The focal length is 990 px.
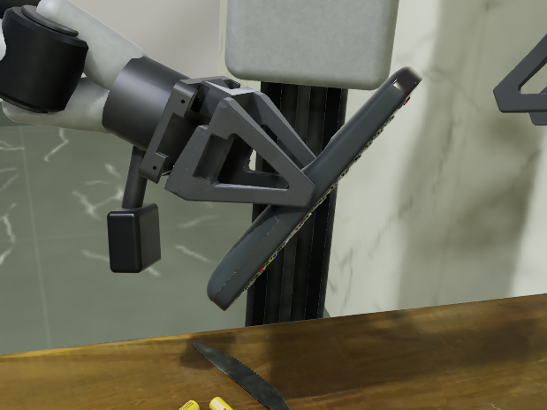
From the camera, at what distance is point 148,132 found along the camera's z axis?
635mm

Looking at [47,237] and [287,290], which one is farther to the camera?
[47,237]

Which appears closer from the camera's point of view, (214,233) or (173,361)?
(173,361)

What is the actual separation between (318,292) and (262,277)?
0.073 meters

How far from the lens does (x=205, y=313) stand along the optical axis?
2.112 metres

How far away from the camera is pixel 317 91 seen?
1.140 meters

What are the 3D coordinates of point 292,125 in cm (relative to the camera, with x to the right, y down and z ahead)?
(2.3, -9.3, 116.3)

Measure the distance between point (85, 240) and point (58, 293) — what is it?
0.226 metres

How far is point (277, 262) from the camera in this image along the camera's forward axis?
1254 mm

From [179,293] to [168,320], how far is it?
0.335 feet

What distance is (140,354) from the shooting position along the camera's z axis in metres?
0.743

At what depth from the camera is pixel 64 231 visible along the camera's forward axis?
93.24 inches

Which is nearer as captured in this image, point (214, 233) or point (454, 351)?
point (454, 351)

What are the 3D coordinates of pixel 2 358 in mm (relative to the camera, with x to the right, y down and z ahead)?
(-198, 112, 729)

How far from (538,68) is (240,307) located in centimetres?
163.3

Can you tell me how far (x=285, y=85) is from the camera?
1.139m

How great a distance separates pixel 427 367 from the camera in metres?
0.751
